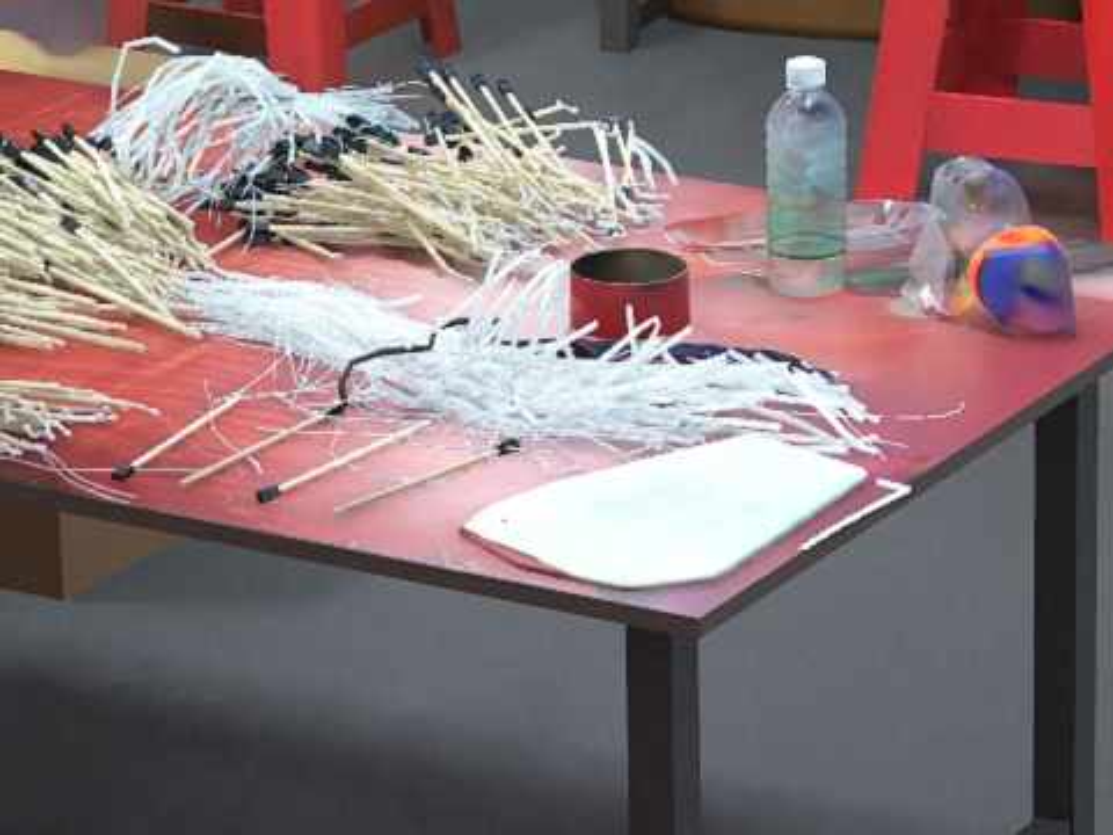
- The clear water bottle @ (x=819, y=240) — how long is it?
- around 0.18 meters
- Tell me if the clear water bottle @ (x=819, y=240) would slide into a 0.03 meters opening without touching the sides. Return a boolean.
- false
